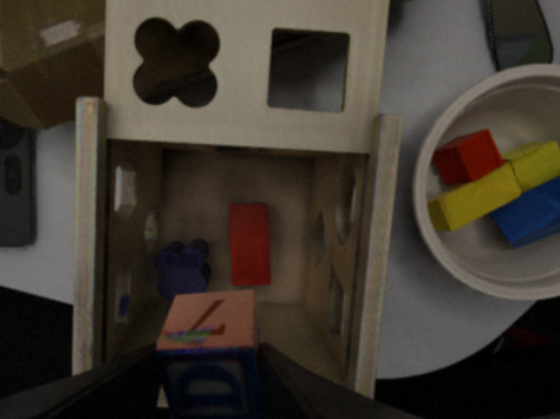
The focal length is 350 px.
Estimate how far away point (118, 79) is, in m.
0.158
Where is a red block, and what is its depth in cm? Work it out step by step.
Pixel: (254, 235)
Opposite edges: (247, 201), (251, 284)
Size in pixels = sqrt((251 - 247)**2 + (284 - 201)**2) = 83 px
Physical size ~ 6.0 cm
Distance from the camera = focal length * physical size / size in pixels = 350 * 6.0 / 83 = 25.3 cm
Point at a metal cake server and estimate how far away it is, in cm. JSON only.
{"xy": [526, 27], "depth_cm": 26.9}
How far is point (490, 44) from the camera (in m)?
0.276
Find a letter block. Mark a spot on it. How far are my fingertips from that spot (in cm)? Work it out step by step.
Where the fingertips would meet: at (206, 354), depth ~ 10.9 cm
Letter block: at (227, 386), depth ~ 10.1 cm
Ahead = object depth - fingertip depth = 10.1 - 10.9 = -0.8 cm
Right of the fingertips ~ 0.6 cm
Down from the fingertips ~ 0.6 cm
Total distance = sqrt(ahead**2 + right**2 + down**2) = sqrt((-0.8)**2 + 0.6**2 + 0.6**2) = 1.2 cm
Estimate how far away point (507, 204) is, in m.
0.261
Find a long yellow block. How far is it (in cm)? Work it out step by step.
Pixel: (464, 203)
Opposite edges: (464, 183), (482, 215)
Size in pixels = sqrt((482 - 464)**2 + (215 - 183)**2) = 37 px
Physical size ~ 2.7 cm
Distance from the camera = focal length * physical size / size in pixels = 350 * 2.7 / 37 = 25.5 cm
